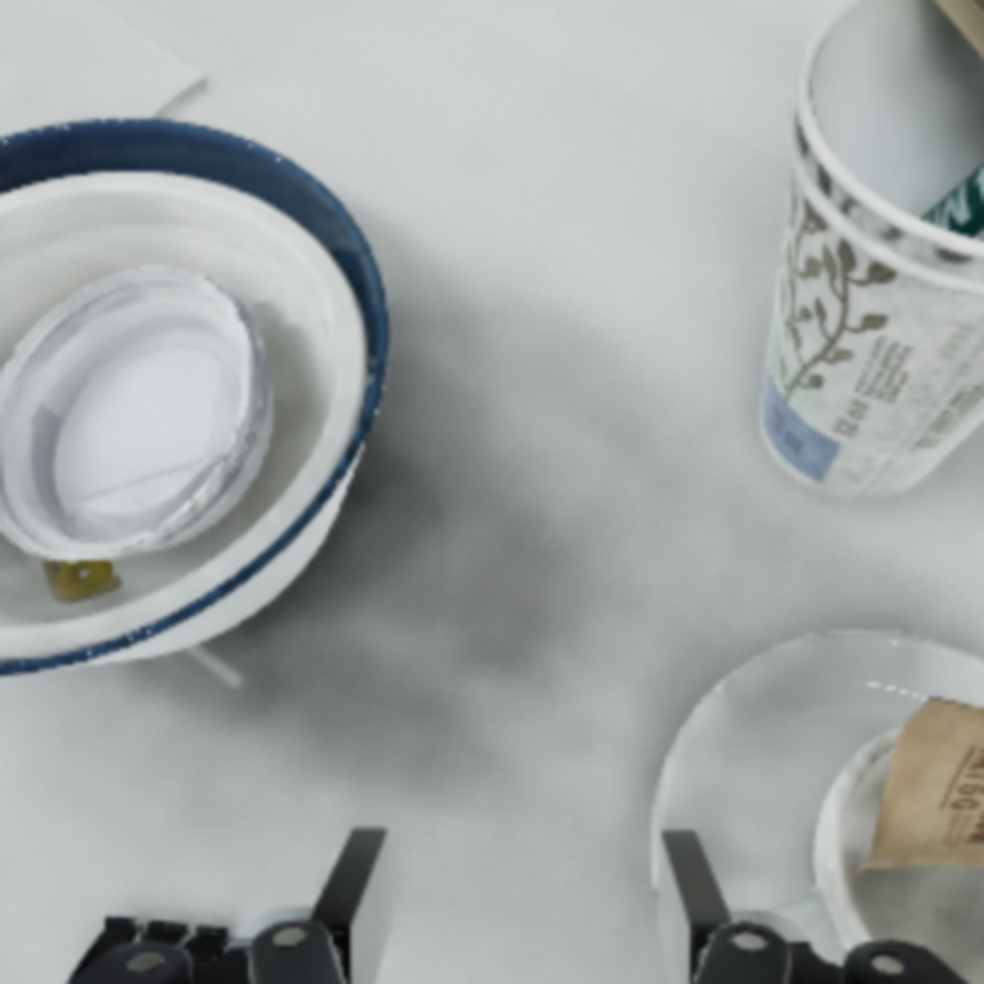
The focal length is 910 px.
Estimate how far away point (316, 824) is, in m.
0.253
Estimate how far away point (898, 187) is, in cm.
25.4
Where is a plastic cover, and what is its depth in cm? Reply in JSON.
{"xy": [236, 481], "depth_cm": 26.1}
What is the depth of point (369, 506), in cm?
29.4
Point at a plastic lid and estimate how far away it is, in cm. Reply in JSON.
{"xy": [113, 379], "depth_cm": 28.8}
